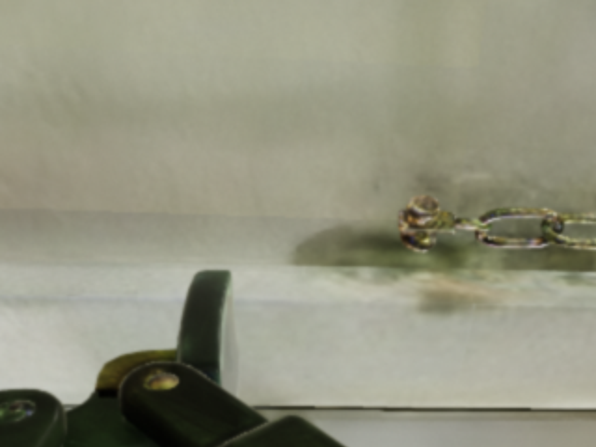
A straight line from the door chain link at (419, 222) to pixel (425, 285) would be 0.023 metres long.
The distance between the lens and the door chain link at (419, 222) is 0.214 metres.
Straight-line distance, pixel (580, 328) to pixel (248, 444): 0.160 metres.
